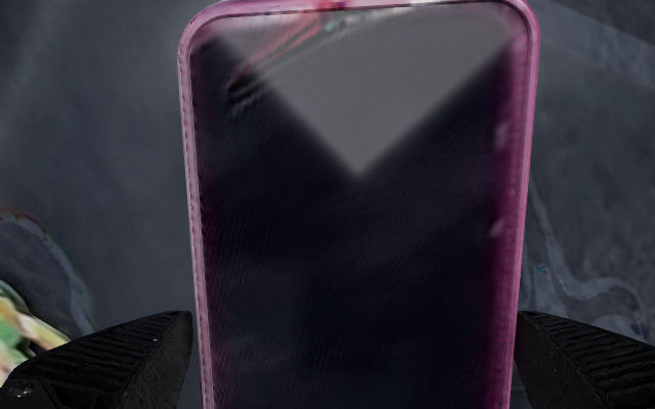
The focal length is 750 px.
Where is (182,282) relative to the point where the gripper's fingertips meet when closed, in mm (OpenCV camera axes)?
(-56, -1, 41)

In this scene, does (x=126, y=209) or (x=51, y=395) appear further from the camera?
(x=126, y=209)

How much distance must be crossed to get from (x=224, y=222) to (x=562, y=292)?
132mm

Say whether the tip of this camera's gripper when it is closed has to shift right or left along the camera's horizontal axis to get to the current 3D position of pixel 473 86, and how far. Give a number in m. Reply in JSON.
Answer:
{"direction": "right", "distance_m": 0.027}

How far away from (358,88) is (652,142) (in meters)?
0.119

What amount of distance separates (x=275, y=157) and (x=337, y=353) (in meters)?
0.054

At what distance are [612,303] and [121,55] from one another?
182 mm

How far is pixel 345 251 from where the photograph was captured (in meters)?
0.185

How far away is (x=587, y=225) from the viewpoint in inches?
9.84

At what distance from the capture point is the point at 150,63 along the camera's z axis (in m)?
0.233

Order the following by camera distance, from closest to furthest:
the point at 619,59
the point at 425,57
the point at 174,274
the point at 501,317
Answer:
1. the point at 425,57
2. the point at 501,317
3. the point at 619,59
4. the point at 174,274

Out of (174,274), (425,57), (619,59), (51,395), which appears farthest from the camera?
(174,274)

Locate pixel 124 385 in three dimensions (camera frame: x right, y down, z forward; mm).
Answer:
(-40, 36, 149)

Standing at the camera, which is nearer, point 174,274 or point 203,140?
point 203,140

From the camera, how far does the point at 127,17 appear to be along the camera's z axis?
22.9 centimetres

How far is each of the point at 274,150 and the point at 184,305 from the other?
102mm

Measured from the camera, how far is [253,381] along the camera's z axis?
0.197 metres

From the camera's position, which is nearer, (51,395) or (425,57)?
(51,395)

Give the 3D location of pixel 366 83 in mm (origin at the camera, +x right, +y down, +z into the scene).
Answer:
(9, -28, 171)

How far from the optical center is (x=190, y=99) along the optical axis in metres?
0.172

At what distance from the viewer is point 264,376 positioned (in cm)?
19.7

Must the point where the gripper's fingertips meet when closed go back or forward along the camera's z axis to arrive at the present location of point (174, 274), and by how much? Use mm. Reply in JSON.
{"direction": "forward", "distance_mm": 40}

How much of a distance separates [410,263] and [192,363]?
11.3cm

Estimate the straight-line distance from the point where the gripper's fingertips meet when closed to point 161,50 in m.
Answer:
0.096

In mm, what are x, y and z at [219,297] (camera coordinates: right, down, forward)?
(-27, 23, 189)

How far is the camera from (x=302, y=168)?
0.178m

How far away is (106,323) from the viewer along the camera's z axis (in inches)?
10.28
